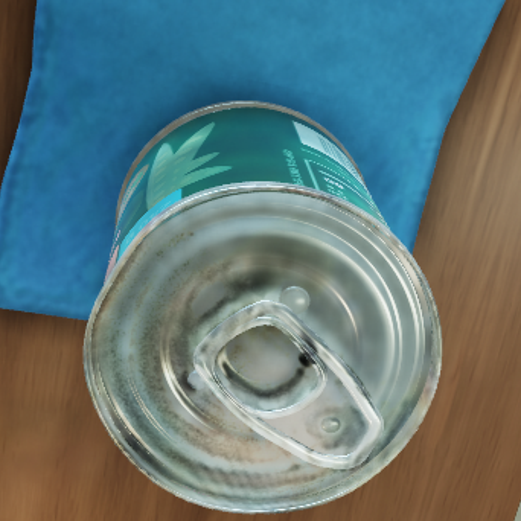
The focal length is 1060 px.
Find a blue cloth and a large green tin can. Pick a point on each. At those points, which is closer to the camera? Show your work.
Blue cloth: pixel (287, 19), depth ≈ 25.6 cm
Large green tin can: pixel (293, 290), depth ≈ 19.9 cm
Compare the depths: 19.9 < 25.6
Closer: large green tin can
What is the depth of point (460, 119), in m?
0.27
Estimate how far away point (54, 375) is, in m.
0.30
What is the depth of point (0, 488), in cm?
31.4
